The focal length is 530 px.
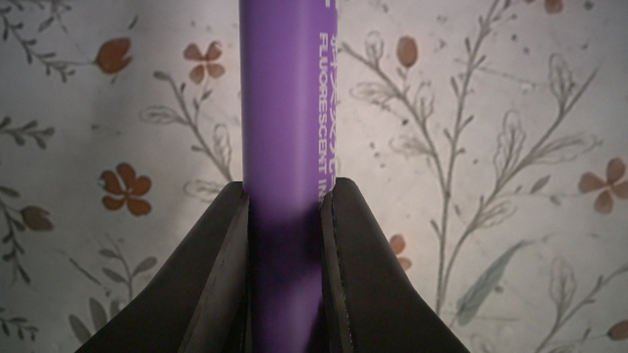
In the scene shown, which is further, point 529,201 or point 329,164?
point 529,201

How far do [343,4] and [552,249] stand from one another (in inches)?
3.49

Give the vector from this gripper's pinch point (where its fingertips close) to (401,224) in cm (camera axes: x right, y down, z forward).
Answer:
(2.9, 0.7, 6.1)

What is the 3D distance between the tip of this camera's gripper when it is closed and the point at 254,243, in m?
0.011

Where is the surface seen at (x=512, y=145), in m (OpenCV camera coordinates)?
(0.054, -0.008, 0.145)

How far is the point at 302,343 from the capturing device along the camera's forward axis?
8.4cm

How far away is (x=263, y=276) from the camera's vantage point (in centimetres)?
8.2

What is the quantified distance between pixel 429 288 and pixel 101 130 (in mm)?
106

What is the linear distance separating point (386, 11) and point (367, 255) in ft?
0.315

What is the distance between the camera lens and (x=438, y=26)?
5.55 inches

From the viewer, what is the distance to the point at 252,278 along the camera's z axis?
0.275 ft

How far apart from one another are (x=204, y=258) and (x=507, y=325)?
11.9 centimetres

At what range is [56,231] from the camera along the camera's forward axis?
165 millimetres

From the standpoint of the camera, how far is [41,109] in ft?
0.518

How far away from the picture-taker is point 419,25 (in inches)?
5.57

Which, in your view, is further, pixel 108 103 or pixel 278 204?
pixel 108 103

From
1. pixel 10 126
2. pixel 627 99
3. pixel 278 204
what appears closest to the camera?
pixel 278 204

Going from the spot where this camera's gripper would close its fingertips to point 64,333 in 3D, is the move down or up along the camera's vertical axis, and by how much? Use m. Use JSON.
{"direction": "down", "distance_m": 0.044}

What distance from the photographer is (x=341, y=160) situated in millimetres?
151

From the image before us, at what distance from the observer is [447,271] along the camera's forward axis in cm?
15.4

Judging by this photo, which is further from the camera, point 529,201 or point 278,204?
point 529,201

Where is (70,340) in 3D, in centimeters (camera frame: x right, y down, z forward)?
(-7.9, 5.3, 17.2)

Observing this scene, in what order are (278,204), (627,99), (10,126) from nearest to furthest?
(278,204), (627,99), (10,126)

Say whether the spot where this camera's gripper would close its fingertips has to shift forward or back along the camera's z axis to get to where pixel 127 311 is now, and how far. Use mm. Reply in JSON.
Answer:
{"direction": "back", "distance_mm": 38}

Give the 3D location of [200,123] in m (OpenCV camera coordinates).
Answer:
(-0.033, -0.015, 0.153)
